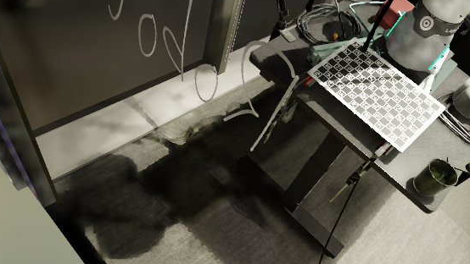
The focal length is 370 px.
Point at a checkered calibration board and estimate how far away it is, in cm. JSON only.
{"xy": [387, 94], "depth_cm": 91.3}
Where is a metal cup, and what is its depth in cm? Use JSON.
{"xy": [447, 176], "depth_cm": 84.3}
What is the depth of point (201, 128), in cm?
176.8
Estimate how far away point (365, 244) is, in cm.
164.7
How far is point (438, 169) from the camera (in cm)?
85.5
